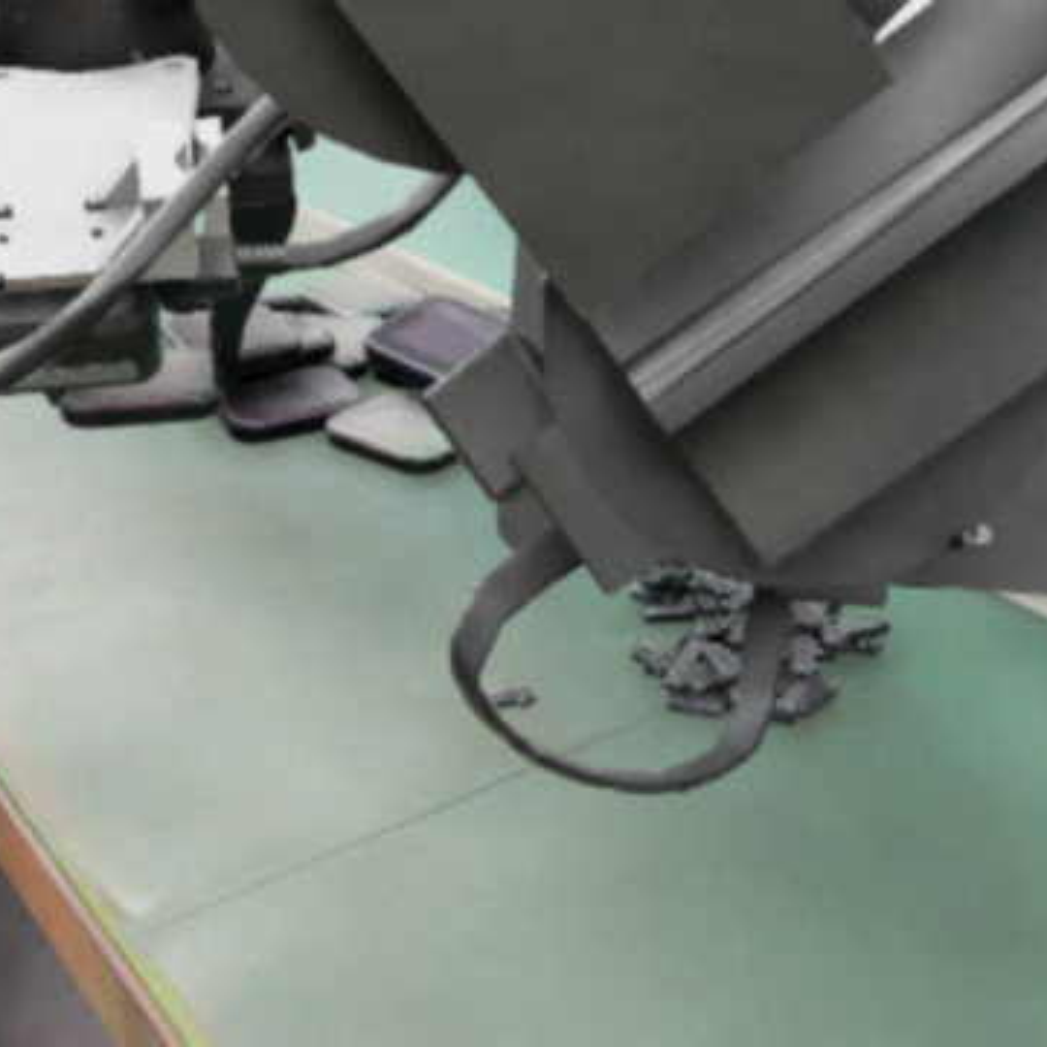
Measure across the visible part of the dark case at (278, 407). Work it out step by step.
Actual span ≈ 4.5 cm
Opposite edges: (218, 423), (357, 388)
Apparent span = √((357 − 218)² + (423 − 388)²) = 143 px
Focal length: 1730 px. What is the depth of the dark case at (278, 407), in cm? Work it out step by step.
Depth = focal length × actual span ÷ apparent span = 1730 × 4.5 ÷ 143 = 54.4 cm
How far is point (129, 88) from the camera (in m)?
0.40
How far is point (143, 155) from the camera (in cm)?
35.0
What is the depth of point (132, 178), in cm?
36.3
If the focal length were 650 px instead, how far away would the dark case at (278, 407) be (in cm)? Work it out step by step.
Depth = focal length × actual span ÷ apparent span = 650 × 4.5 ÷ 143 = 20.5 cm
